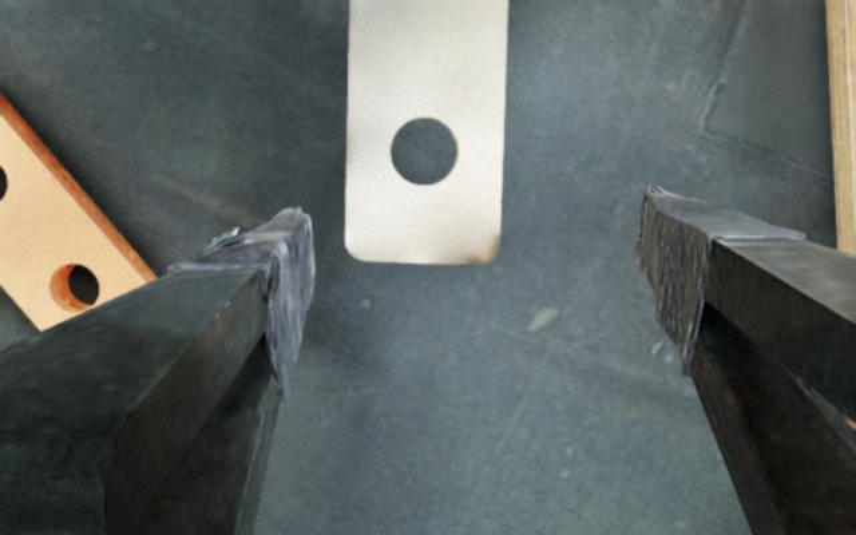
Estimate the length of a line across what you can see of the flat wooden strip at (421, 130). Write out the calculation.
True size ~ 3.0 cm
Endpoints: (346, 129), (503, 133)
Apparent size = sqrt((503 - 346)**2 + (133 - 129)**2) = 157 px
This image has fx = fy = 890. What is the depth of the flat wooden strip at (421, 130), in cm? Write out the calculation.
Depth = focal length * true size / apparent size = 890 * 3.0 / 157 = 17.0 cm
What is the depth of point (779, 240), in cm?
11.6
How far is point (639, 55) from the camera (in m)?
0.242
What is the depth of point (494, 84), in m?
0.168
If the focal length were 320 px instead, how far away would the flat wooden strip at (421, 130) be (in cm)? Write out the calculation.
Depth = focal length * true size / apparent size = 320 * 3.0 / 157 = 6.1 cm
